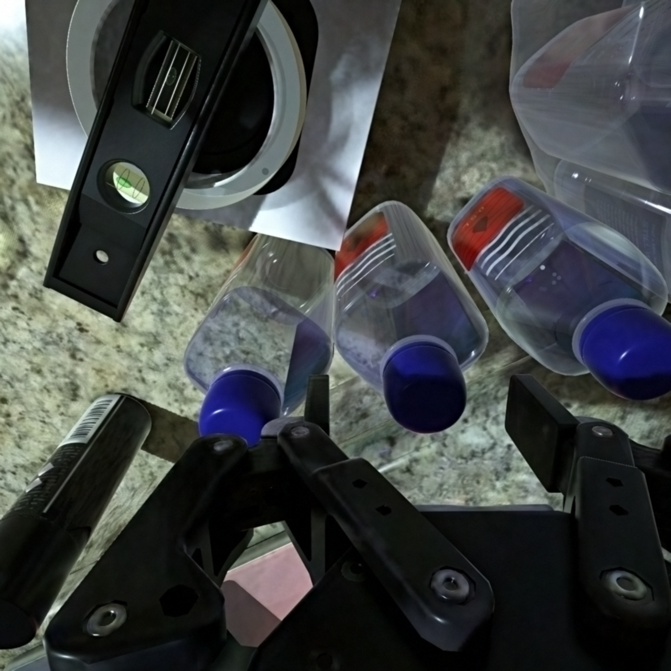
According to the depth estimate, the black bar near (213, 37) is 18 cm from the camera.
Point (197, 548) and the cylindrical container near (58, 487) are 26 cm apart.
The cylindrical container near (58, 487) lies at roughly 30 cm from the camera.
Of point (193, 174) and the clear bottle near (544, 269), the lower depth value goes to the clear bottle near (544, 269).
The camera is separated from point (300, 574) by 29 cm.
